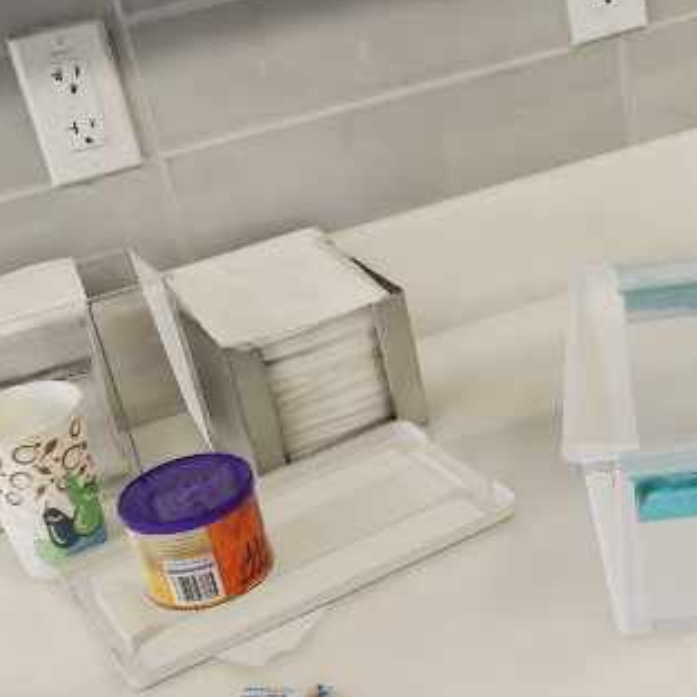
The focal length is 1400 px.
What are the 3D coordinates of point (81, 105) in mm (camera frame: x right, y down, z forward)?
(-198, -181, 1076)

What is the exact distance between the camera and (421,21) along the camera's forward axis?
1.13 metres

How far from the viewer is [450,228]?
117.9cm

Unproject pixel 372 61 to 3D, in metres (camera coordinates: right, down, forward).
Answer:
(0.021, -0.229, 1.134)

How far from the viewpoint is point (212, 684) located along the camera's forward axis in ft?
2.66

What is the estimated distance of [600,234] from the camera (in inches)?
48.06

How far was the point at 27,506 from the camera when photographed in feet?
3.06

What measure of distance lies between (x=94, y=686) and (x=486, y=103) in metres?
0.59

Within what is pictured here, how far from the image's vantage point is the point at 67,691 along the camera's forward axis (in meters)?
0.84

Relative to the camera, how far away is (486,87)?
1.17 metres

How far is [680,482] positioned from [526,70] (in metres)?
0.55

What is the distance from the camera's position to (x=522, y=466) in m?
0.97
